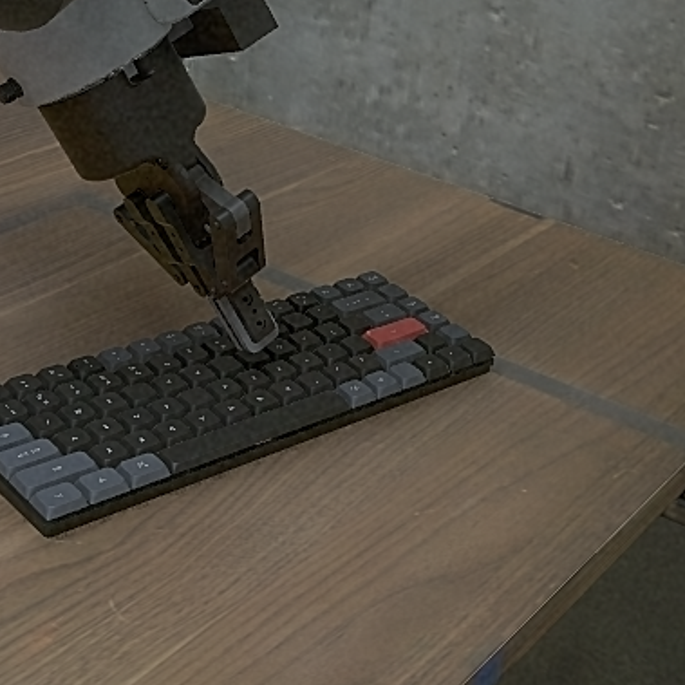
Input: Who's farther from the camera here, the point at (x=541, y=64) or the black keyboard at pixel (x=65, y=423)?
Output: The point at (x=541, y=64).
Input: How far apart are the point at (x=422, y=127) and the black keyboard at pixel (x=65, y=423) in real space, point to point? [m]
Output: Roughly 0.489 m.
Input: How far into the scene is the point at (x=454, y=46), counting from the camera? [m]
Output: Roughly 1.136 m.
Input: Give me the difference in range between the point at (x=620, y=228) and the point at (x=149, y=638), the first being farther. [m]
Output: Roughly 0.426 m.
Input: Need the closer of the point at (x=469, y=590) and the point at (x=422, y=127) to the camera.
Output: The point at (x=469, y=590).
